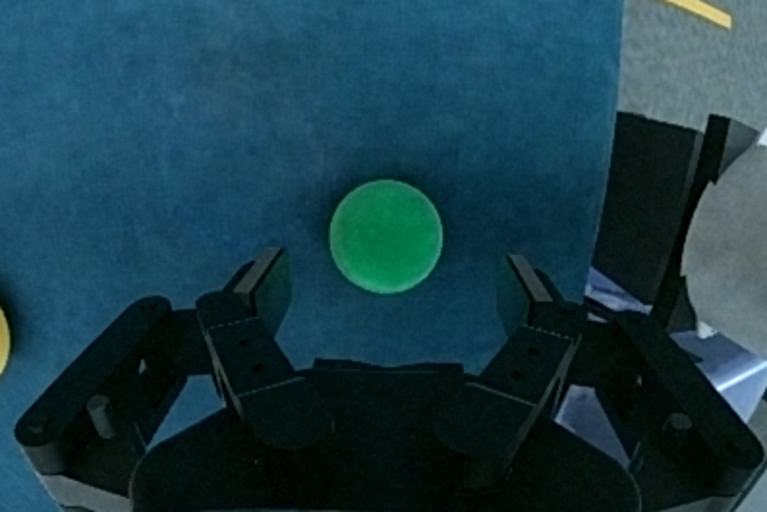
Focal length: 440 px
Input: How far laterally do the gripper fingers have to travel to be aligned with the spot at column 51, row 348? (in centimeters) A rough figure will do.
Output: Left: 21 cm.
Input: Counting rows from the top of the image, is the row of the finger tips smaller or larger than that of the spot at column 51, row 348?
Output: Smaller.
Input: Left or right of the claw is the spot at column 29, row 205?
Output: Left.
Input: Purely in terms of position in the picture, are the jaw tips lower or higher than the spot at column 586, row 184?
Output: Lower.
